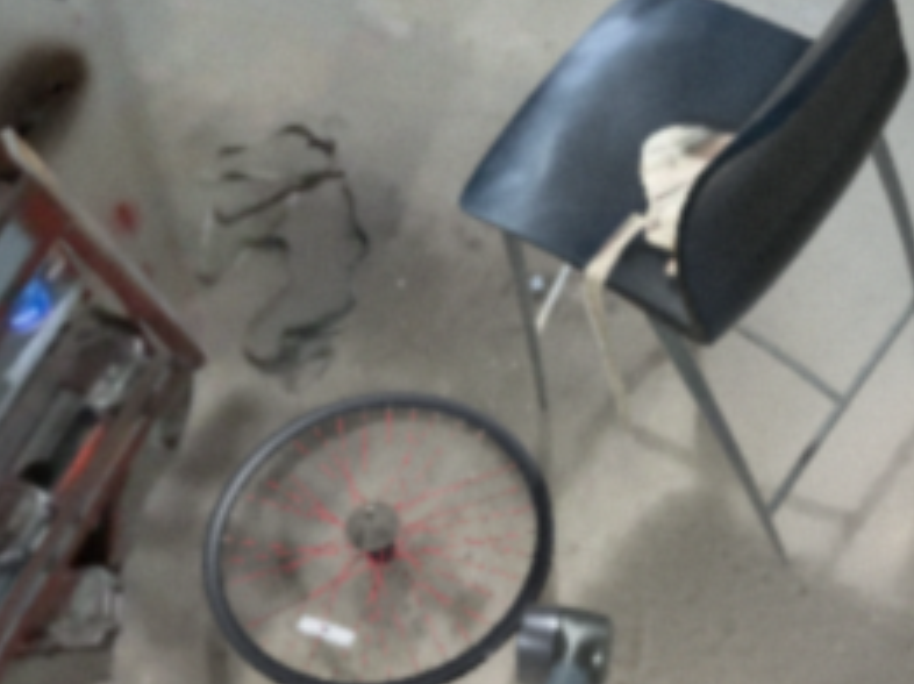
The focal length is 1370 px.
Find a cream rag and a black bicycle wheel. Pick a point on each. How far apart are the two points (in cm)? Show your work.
Cream rag: pixel (678, 155), depth ≈ 171.4 cm
Black bicycle wheel: pixel (507, 622), depth ≈ 214.7 cm
Difference across the image ≈ 69.3 cm
Depth difference = 214.7 - 171.4 = 43.3 cm
Straight-line distance = √(difference across the image² + depth difference²) = √(69.3² + 43.3²) = 81.7 cm
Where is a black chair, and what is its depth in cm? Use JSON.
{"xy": [709, 82], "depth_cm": 177.6}
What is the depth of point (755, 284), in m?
1.590
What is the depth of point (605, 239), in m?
1.698
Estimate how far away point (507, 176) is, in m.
1.781
